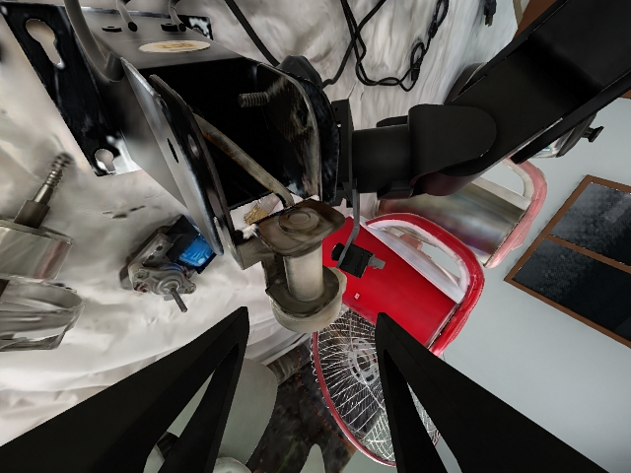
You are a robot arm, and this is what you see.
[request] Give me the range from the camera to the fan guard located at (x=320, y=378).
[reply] 443 mm
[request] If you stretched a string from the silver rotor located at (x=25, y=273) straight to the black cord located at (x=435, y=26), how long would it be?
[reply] 523 mm
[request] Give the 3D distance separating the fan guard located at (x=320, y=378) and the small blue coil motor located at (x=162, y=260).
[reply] 360 mm
